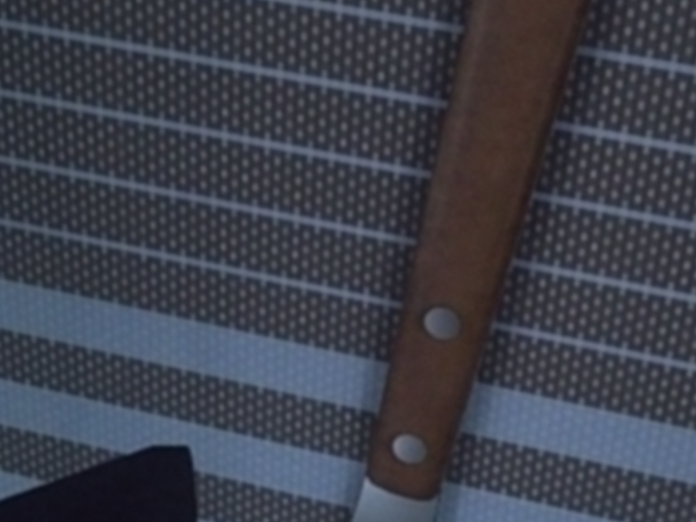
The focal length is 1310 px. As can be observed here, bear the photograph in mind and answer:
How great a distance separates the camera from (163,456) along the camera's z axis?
0.280 feet

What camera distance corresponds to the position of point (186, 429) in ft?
0.831

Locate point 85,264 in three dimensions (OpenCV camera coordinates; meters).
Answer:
(-0.048, 0.001, 0.243)

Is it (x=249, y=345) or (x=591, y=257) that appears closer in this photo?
(x=591, y=257)

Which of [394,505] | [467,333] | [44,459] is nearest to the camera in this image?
[467,333]

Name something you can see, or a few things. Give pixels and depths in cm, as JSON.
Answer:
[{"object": "knife", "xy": [488, 194], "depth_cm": 19.9}]

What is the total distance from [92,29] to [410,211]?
6.1cm

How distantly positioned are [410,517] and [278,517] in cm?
3.1

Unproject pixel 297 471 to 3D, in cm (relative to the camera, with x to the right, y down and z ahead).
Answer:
(-0.9, 4.0, 25.0)

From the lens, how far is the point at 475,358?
0.214 meters

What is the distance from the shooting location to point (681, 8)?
0.190 metres

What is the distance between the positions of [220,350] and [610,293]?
0.073m

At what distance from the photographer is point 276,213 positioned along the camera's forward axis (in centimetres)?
22.6

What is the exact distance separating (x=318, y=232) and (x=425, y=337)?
2.7cm

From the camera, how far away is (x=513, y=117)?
0.192 m

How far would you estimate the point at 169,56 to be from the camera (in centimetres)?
21.9

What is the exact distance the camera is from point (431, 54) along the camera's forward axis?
0.205m

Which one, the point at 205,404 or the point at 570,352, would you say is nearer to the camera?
the point at 570,352
